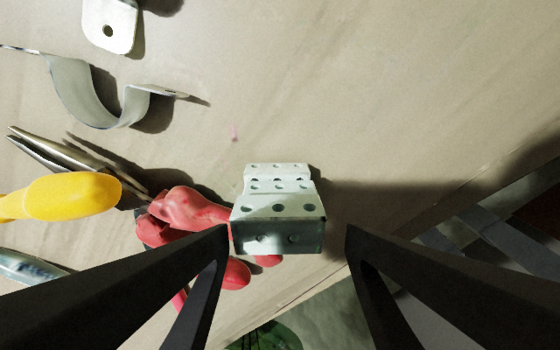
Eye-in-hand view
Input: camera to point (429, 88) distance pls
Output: roughly 9.2 centimeters
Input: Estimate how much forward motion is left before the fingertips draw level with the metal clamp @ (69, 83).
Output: roughly 2.3 centimeters
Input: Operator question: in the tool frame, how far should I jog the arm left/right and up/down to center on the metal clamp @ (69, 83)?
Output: 9.8 centimeters left and 6.4 centimeters up
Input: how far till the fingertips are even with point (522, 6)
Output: roughly 3.0 centimeters
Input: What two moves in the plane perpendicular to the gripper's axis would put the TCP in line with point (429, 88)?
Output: 7.5 centimeters right and 6.4 centimeters up
